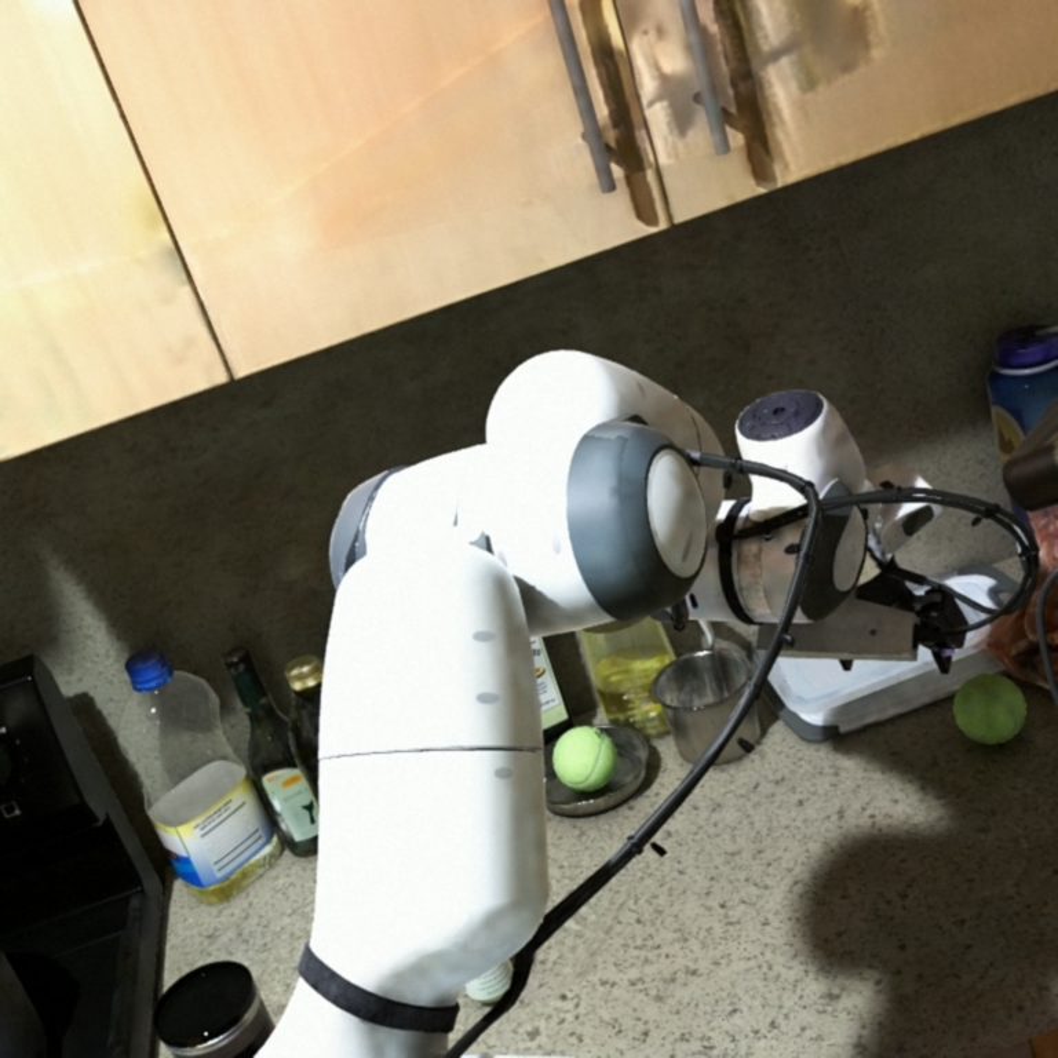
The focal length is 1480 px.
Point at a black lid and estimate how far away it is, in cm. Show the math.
Position in the image: (188, 1009)
Endpoints: (157, 1035), (250, 973)
Apparent size = √((250 - 157)² + (1035 - 973)²) = 112 px
Real size ≈ 7.7 cm
Distance from the camera = focal length · real size / apparent size = 1480 · 7.7 / 112 = 101.8 cm
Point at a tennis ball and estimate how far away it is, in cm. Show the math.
Position in the image: (980, 717)
Endpoints: (953, 708), (1026, 708)
Apparent size = 1026 - 953 = 73 px
Real size ≈ 6.6 cm
Distance from the camera = focal length · real size / apparent size = 1480 · 6.6 / 73 = 133.8 cm
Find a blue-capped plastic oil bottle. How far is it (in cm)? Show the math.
Position in the image: (199, 765)
Endpoints: (146, 809), (245, 767)
Apparent size = √((245 - 146)² + (809 - 767)²) = 108 px
Real size ≈ 10.8 cm
Distance from the camera = focal length · real size / apparent size = 1480 · 10.8 / 108 = 148.0 cm
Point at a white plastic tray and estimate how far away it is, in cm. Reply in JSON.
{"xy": [886, 699], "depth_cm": 151.8}
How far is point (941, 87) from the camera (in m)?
1.158
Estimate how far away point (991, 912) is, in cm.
123.1
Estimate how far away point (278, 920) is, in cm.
150.6
